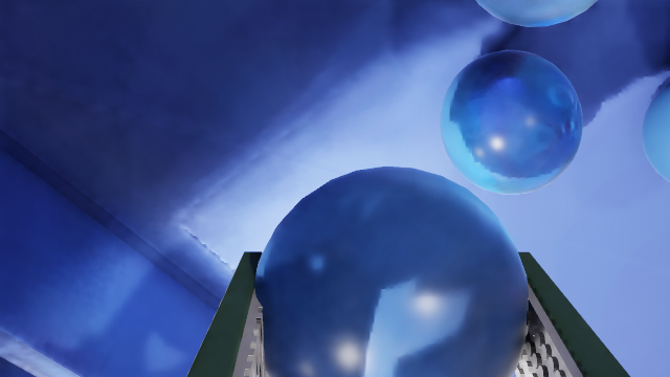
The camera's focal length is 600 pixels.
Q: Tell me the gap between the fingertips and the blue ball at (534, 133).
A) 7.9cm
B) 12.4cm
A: B) 12.4cm
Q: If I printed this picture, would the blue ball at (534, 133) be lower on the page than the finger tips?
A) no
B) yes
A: A) no
